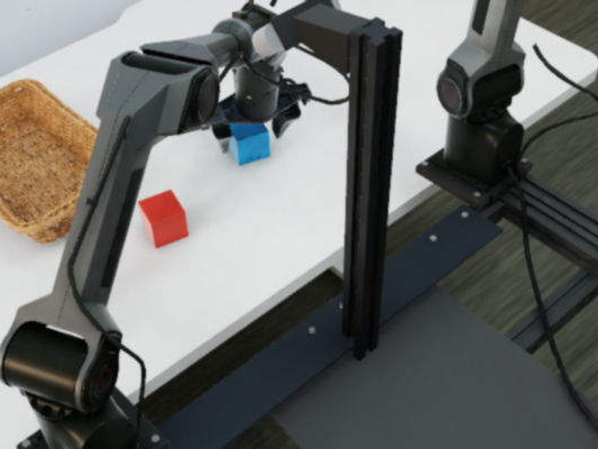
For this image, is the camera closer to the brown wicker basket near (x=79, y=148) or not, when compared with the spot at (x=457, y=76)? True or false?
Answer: false
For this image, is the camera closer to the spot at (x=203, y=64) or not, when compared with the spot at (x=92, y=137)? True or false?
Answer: true
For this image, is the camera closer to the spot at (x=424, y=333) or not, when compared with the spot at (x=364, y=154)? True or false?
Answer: false
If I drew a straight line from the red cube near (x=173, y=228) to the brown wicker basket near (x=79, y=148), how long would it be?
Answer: about 22.7 cm
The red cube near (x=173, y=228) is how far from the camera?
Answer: about 115.4 cm
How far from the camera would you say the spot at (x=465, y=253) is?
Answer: about 106.3 cm
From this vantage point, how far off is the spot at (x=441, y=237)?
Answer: about 108.2 cm
